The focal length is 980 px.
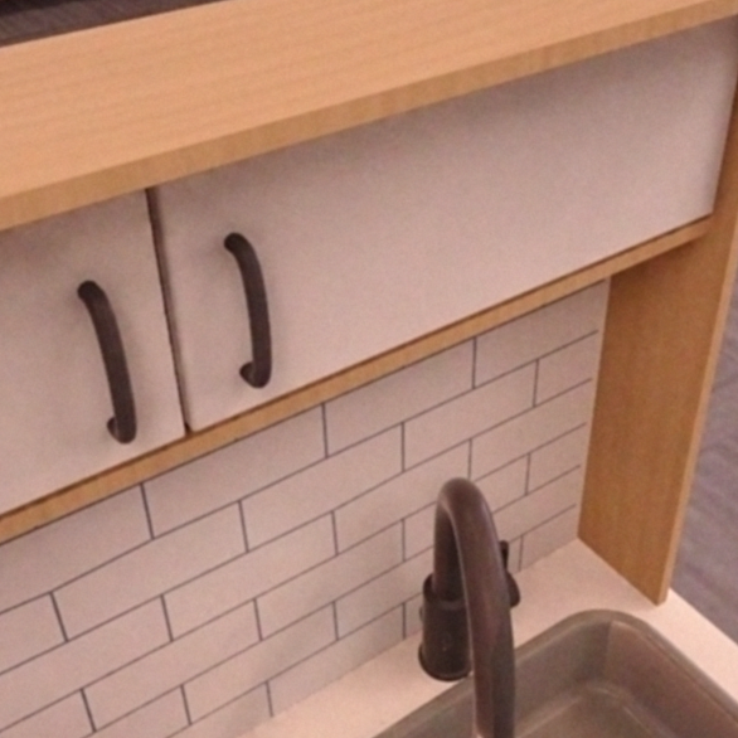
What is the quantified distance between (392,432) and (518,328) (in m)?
0.10

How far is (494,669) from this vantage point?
455 mm

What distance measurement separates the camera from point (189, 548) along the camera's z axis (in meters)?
0.50

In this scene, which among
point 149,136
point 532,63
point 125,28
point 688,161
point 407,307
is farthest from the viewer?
point 688,161

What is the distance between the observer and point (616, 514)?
0.67 m

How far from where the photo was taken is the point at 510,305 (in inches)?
17.52

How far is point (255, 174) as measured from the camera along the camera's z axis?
13.00 inches

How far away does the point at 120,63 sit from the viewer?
1.015 feet

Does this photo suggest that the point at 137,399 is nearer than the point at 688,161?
Yes

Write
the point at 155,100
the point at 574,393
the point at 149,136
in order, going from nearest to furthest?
the point at 149,136 → the point at 155,100 → the point at 574,393

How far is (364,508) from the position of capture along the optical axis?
0.56 m

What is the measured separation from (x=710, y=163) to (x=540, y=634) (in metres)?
0.33

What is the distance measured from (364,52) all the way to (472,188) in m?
0.10

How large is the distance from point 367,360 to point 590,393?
10.57 inches

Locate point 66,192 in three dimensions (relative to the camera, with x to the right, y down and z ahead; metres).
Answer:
(-0.077, -0.045, 0.245)

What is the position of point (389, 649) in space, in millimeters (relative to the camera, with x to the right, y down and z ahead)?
(13, 181, 651)

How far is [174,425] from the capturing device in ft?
1.20

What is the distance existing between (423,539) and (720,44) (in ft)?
1.09

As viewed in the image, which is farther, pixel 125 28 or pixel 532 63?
pixel 125 28

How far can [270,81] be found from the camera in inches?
11.56

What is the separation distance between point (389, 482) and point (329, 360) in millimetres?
184

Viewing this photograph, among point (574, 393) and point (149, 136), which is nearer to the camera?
point (149, 136)

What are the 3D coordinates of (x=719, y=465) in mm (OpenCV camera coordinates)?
(600, 163, 1702)
